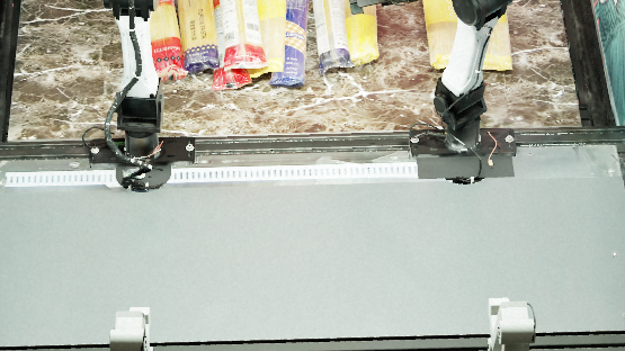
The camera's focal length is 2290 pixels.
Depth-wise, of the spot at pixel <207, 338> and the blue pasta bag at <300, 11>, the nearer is the spot at pixel <207, 338>.
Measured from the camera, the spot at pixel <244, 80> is 4.4 meters away.
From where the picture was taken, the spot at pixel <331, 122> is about 4.4 meters away.
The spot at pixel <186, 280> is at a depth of 4.1 meters.
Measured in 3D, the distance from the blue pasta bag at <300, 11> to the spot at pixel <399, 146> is 0.4 meters.
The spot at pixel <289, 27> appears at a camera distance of 4.5 meters.
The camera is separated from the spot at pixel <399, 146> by 4.3 meters.
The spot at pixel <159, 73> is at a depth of 4.4 meters.
